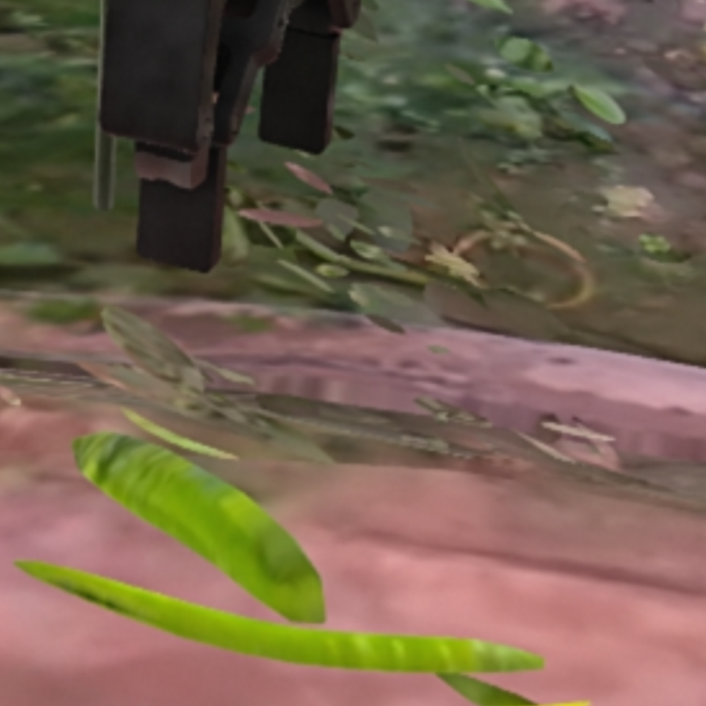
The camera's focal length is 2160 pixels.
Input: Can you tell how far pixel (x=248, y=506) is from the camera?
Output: Approx. 32.3 inches
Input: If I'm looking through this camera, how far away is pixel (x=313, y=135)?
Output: Approx. 25.8 inches
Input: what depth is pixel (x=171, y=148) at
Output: Approx. 21.7 inches
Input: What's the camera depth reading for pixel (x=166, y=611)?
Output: Approx. 31.1 inches
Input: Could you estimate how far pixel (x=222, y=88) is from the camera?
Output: Approx. 21.8 inches
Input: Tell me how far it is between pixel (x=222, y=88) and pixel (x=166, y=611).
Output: Approx. 11.4 inches
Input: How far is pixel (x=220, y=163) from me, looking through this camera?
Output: Approx. 22.3 inches
